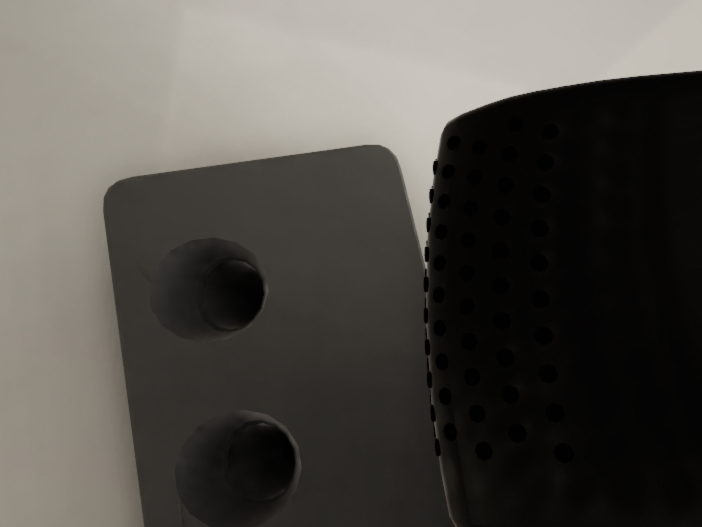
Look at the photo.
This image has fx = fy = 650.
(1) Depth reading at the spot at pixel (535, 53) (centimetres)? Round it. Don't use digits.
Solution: sixteen centimetres
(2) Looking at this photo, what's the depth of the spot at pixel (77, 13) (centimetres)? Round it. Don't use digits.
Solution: fifteen centimetres
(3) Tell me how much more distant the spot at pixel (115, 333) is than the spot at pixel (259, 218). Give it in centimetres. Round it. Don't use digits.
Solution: three centimetres
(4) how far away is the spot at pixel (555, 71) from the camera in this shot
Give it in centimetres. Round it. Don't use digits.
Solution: sixteen centimetres
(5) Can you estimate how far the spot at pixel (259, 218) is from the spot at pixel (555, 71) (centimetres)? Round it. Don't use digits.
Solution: ten centimetres
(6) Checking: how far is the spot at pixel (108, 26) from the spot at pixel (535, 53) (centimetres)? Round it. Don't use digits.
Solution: ten centimetres
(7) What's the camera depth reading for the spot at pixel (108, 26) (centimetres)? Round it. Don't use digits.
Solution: fifteen centimetres
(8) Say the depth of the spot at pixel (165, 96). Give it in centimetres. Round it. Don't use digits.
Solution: fourteen centimetres
